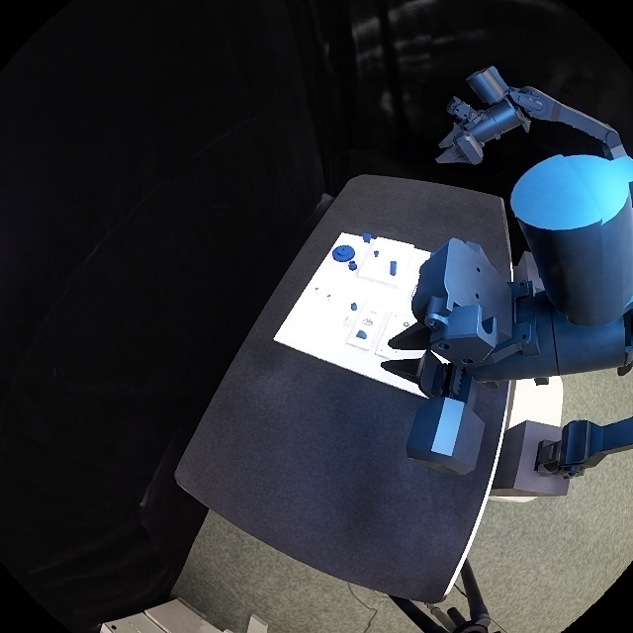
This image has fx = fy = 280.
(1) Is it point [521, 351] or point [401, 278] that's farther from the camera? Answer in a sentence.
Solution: From the camera's viewpoint, the farther of point [521, 351] and point [401, 278] is point [401, 278].
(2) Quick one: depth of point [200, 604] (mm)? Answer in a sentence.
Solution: Along the camera's viewing axis, point [200, 604] is 790 millimetres out.
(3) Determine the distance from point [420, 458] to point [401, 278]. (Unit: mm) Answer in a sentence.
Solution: A string stretched from point [420, 458] to point [401, 278] would measure 545 millimetres.
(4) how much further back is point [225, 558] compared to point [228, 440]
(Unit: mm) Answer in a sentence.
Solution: With point [228, 440] set to zero depth, point [225, 558] sits at 458 millimetres.
